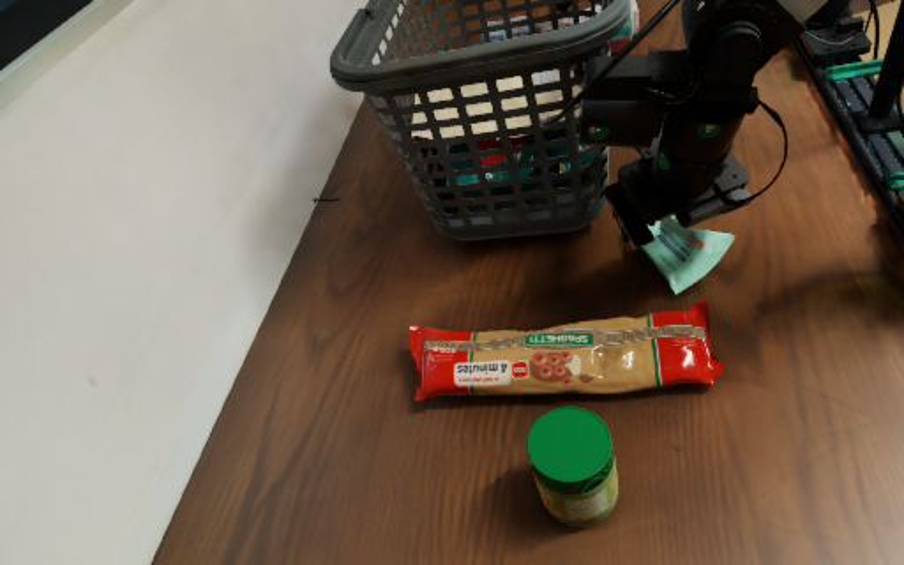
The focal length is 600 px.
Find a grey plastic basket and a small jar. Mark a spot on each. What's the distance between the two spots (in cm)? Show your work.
Grey plastic basket: at (468, 202), depth ≈ 71.4 cm
Small jar: at (599, 500), depth ≈ 47.4 cm
Difference across the image ≈ 28.3 cm
Depth difference = 71.4 − 47.4 = 24.0 cm
Straight-line distance = √(difference across the image² + depth difference²) = √(28.3² + 24.0²) = 37.1 cm
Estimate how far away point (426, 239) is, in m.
0.826
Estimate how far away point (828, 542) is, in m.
0.451
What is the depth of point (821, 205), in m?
0.687
